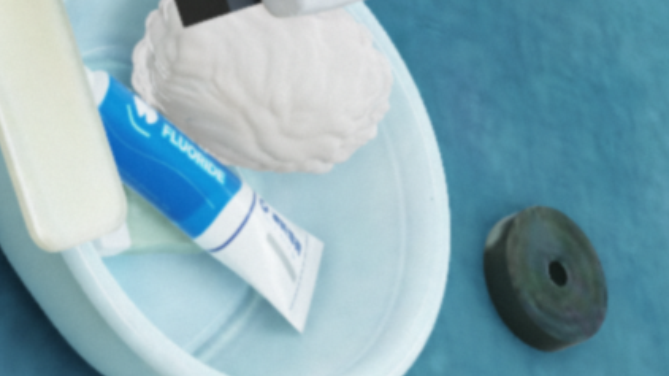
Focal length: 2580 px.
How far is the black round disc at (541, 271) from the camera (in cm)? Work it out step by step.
True span ≈ 7.8 cm
Edges: (518, 212), (571, 345)
Span in pixels = √((571 − 518)² + (345 − 212)²) = 143 px
Distance from the camera = focal length × true span ÷ span in pixels = 2580 × 7.8 ÷ 143 = 140.7 cm
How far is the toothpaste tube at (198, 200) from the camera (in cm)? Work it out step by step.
True span ≈ 3.6 cm
Edges: (177, 226), (226, 168)
Span in pixels = √((226 − 177)² + (226 − 168)²) = 76 px
Distance from the camera = focal length × true span ÷ span in pixels = 2580 × 3.6 ÷ 76 = 122.2 cm
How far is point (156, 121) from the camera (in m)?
1.206
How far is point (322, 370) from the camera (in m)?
1.212
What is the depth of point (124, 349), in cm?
114.9
